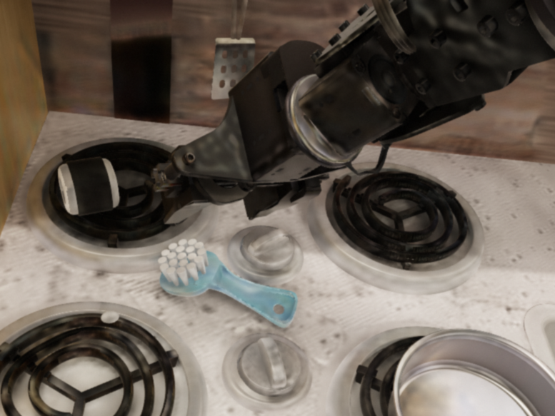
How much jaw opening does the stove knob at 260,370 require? 35 millimetres.
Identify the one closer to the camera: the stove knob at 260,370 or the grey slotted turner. The stove knob.
